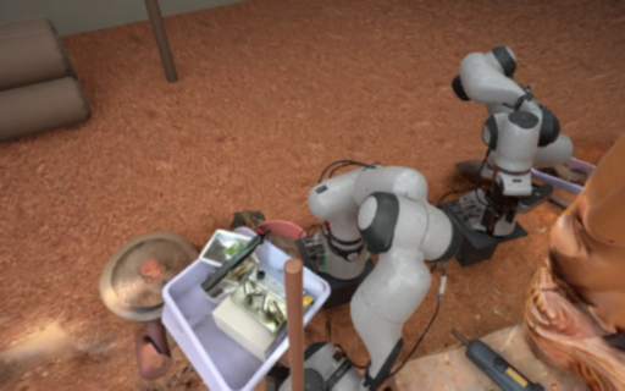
How far from the brown pole at x=294, y=282 is the lavender plastic box at x=220, y=368?
[A] 38 centimeters
[B] 60 centimeters
[C] 150 centimeters
[D] 95 centimeters
[B]
please estimate depth for the lavender plastic box at x=220, y=368
[A] 34 centimeters
[B] 85 centimeters
[C] 54 centimeters
[B]
Next, the distance between the reddish-brown cylinder at x=150, y=367 and point x=414, y=265.
[A] 93 centimeters
[B] 43 centimeters
[C] 431 centimeters
[D] 200 centimeters
[A]
What's the camera depth reading for the brown pole at x=294, y=282?
[A] 66 centimeters
[B] 37 centimeters
[C] 11 centimeters
[D] 20 centimeters
[B]
Give me the range from the camera to the reddish-brown cylinder at x=150, y=367.
[A] 117 centimeters
[B] 257 centimeters
[A]
What distance is point x=414, y=265 from the camera at?
[A] 41 centimeters
[B] 25 centimeters
[C] 69 centimeters
[D] 15 centimeters
[C]
From where this photo was taken, how far away is point x=560, y=326?
[A] 89 centimeters
[B] 137 centimeters
[C] 57 centimeters
[A]
Based on this photo, what's the distance between point x=620, y=307 and point x=560, y=326?
[A] 14 centimeters
[B] 10 centimeters
[A]
